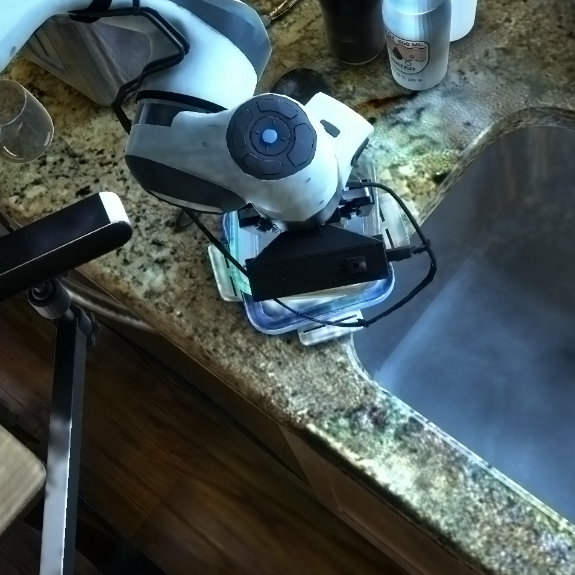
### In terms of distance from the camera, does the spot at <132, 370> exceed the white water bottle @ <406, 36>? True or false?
True

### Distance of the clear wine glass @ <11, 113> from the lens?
Measured from the camera, the clear wine glass @ <11, 113> is 1.298m away.

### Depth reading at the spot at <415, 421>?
From the lens, the spot at <415, 421> is about 1.091m away.

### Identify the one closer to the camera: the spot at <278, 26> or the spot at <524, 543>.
Out of the spot at <278, 26> and the spot at <524, 543>, closest to the camera is the spot at <524, 543>.

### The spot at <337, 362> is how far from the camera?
The camera sees the spot at <337, 362> at a depth of 1.128m.

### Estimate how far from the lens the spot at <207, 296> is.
The spot at <207, 296> sits 1.180m from the camera.

